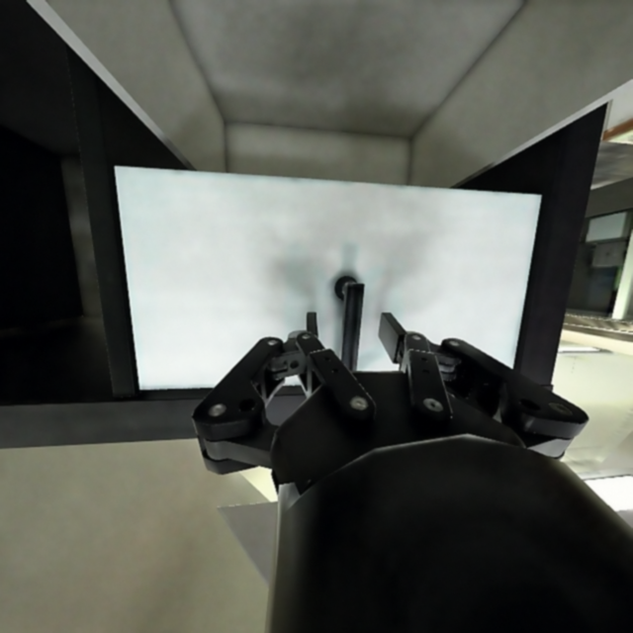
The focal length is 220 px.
Prompt: How far is the fingertip position from the spot at pixel 414,141 in m?
Response: Straight-line range from the fingertips to the spot at pixel 414,141: 0.344 metres.

Prompt: The gripper needs to line up with the spot at pixel 596,25; what side-to-side move does that take in m?
Response: To be in line with the spot at pixel 596,25, the fingertips should slide 0.148 metres right.

Prompt: The spot at pixel 457,106 sits on which side of the fingers, left or right?
Response: In the photo, the spot at pixel 457,106 is found to the right of the gripper.

Prompt: How far above or below the gripper's pointing line is the spot at pixel 457,106 in the wrist camera image in m?
Response: Viewed through the wrist-mounted camera, the spot at pixel 457,106 is displaced vertically from the gripper's boresight by 0.194 metres up.

Prompt: how far is the spot at pixel 596,25 in front of gripper along the direction its pointing
Use m.
Response: Along the tool axis, the spot at pixel 596,25 sits beyond the tool tip by 0.034 metres.

